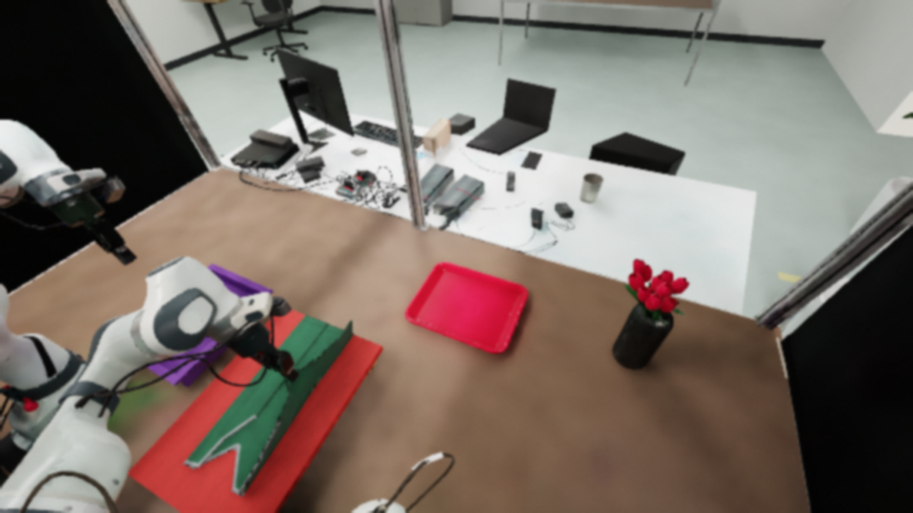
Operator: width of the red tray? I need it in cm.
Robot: 33.8
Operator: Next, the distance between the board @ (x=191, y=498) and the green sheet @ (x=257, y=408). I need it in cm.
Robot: 19.9
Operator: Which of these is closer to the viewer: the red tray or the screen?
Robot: red tray
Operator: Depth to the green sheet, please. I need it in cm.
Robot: 88.9
